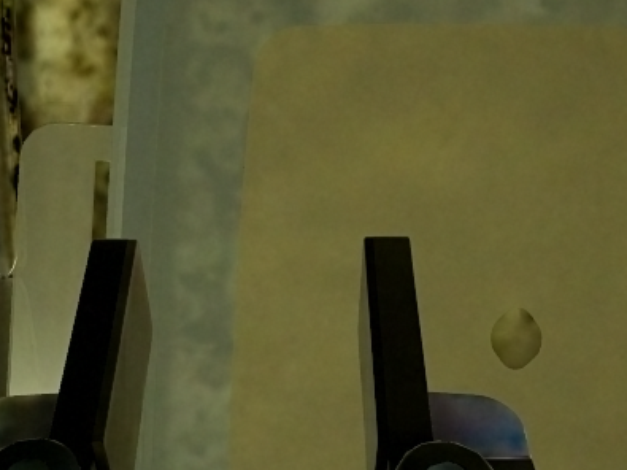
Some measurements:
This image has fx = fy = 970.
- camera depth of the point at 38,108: 21.9 centimeters
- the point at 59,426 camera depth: 11.7 centimeters
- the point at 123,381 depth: 12.9 centimeters
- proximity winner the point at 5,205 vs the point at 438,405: The point at 438,405
